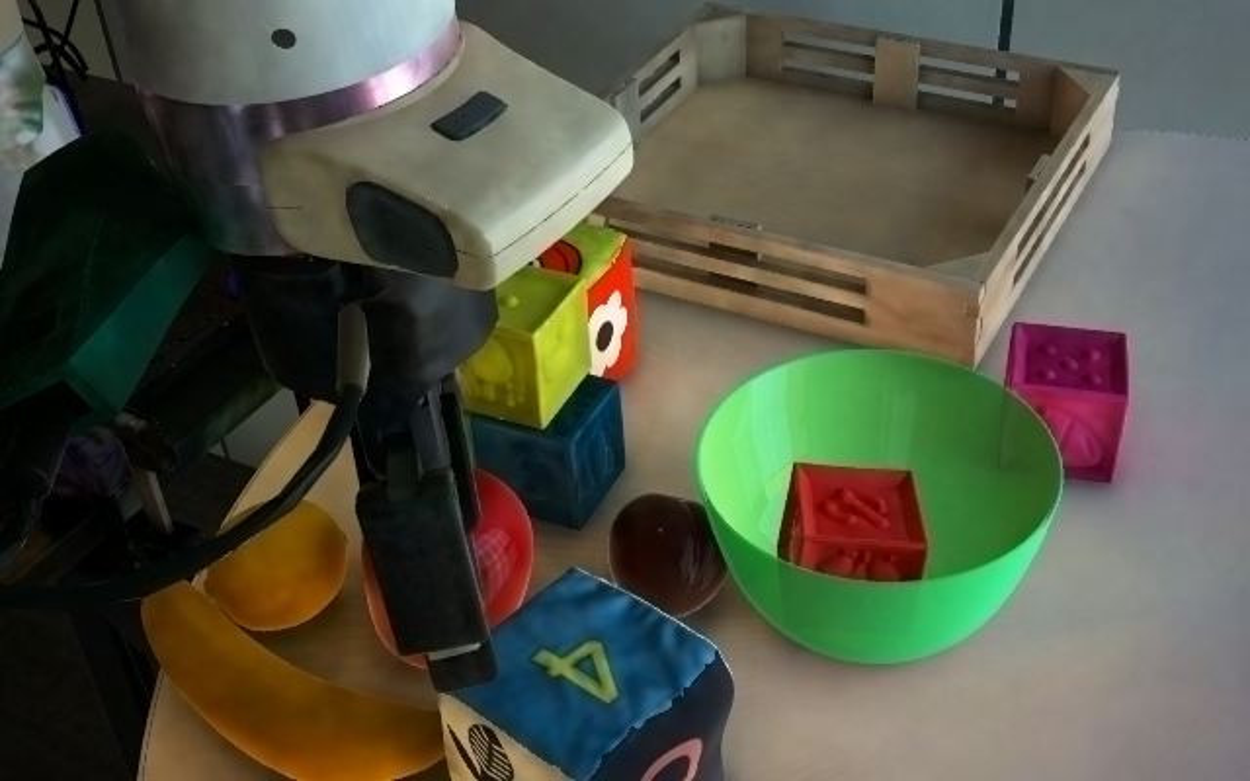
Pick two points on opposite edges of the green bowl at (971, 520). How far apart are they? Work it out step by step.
Real span ≈ 15.2 cm
Opposite edges: (709, 417), (1023, 574)
Apparent span = √((1023 - 709)² + (574 - 417)²) = 351 px
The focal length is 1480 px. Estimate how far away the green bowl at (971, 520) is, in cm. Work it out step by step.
Distance from the camera = focal length × real span / apparent span = 1480 × 15.2 / 351 = 64.1 cm
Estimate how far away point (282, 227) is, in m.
0.383
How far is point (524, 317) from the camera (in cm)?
68.4
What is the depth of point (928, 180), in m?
0.961
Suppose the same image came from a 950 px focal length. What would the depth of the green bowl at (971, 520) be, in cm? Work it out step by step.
Distance from the camera = focal length × real span / apparent span = 950 × 15.2 / 351 = 41.1 cm
